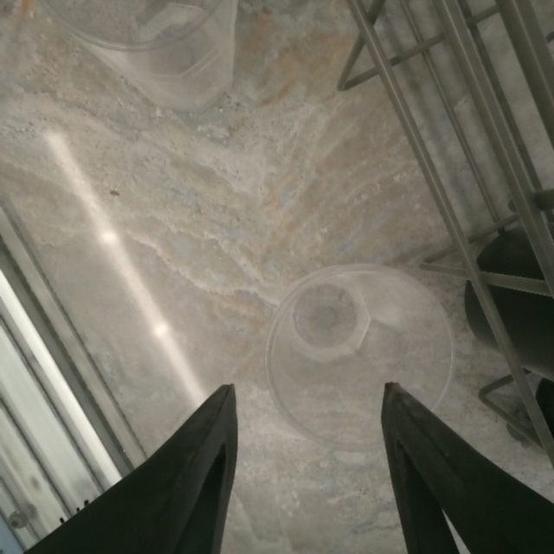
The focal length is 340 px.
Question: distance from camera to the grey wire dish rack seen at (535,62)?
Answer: About 6.9 centimeters.

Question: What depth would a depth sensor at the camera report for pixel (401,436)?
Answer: About 7.8 centimeters.

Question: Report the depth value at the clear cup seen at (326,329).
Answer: About 22.6 centimeters.

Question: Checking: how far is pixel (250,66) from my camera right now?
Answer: About 21.8 centimeters.

